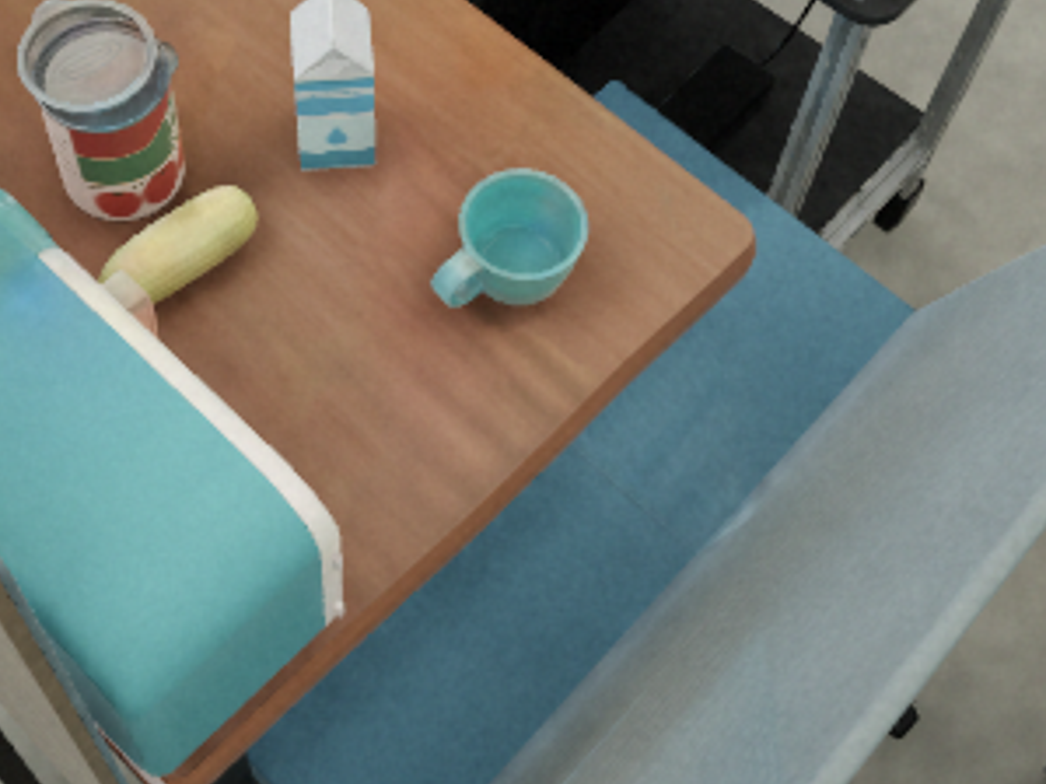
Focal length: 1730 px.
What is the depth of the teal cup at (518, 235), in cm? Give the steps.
Physical span ≈ 6.5 cm
Endpoints: (493, 298), (545, 171)
Span in the image = sqrt((545 - 493)^2 + (298 - 171)^2) = 137 px
Depth = focal length * physical span / span in the image = 1730 * 6.5 / 137 = 82.1 cm
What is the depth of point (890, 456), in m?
0.819
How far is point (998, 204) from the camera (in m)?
1.621
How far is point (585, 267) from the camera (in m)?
0.837
